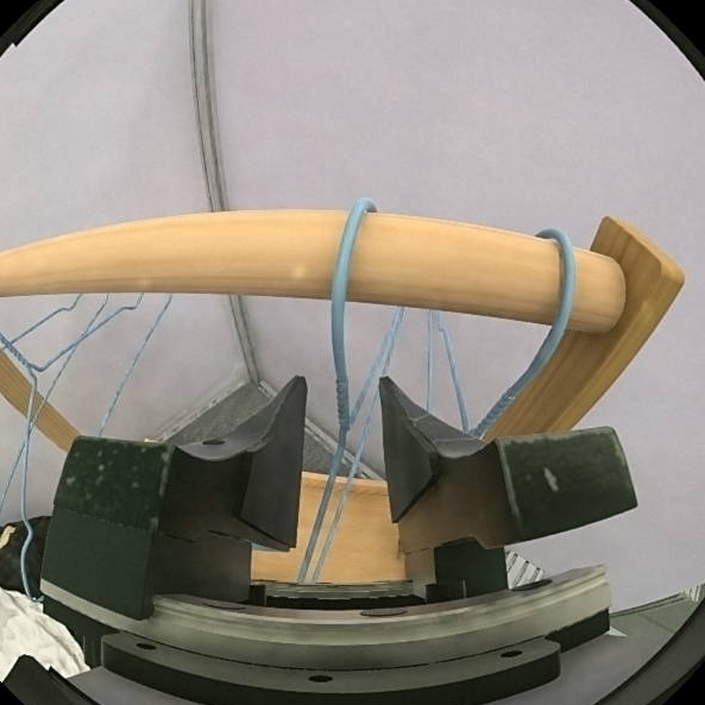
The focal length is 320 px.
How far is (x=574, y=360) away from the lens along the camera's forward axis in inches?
4.37

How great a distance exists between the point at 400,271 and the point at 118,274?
0.322ft

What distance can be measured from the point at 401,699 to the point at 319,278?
9.1 cm

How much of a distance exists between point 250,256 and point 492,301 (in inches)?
2.82

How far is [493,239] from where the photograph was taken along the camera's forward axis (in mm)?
84

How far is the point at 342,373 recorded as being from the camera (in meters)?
0.111

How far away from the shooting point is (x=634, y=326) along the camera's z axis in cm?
7.7

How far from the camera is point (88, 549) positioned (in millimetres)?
26

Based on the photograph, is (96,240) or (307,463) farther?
(307,463)

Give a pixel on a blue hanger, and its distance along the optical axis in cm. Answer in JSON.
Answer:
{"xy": [340, 278], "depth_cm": 8.3}

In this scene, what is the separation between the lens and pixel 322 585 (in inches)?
3.46

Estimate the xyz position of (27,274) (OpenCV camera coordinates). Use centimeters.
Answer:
(-15.5, -3.9, 9.6)

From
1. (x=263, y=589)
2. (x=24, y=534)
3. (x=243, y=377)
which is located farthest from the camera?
(x=243, y=377)

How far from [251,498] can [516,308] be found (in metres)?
0.088

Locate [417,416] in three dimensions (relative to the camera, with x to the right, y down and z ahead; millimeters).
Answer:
(20, 19, 94)

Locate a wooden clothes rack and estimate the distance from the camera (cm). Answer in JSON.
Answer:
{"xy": [211, 246], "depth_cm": 8.8}

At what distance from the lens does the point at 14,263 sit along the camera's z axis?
0.316ft

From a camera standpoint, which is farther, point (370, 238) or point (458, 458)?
point (370, 238)

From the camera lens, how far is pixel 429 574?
6.9 cm
